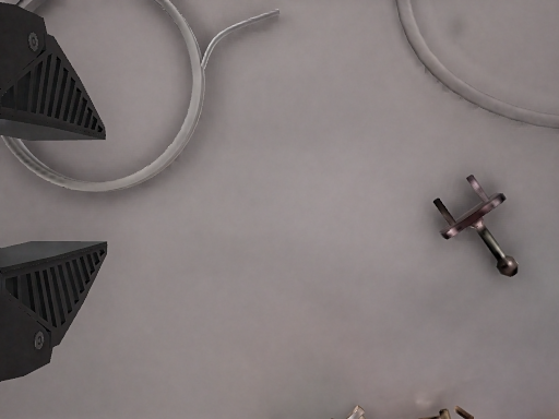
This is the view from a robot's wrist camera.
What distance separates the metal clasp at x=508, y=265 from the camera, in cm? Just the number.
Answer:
22.2
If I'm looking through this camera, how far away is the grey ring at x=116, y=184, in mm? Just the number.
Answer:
233
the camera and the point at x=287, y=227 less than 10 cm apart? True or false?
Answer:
False.
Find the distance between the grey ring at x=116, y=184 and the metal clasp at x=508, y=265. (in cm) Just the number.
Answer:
15.2
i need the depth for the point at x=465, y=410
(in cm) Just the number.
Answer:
23.3
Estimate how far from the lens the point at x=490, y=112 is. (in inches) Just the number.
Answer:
9.0
